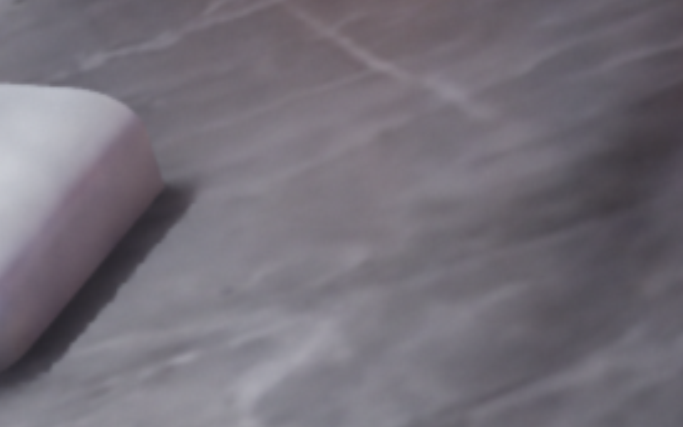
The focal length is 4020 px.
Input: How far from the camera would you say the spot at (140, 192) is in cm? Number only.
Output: 38
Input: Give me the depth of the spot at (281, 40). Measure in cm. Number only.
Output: 40
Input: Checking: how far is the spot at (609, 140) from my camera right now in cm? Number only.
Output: 37
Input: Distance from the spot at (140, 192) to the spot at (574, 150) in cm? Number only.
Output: 4
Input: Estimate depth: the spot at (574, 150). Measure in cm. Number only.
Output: 37
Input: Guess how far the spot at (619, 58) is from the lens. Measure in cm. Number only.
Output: 38
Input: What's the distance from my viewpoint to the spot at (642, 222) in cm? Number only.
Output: 35
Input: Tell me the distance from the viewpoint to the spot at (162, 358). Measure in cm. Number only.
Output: 35
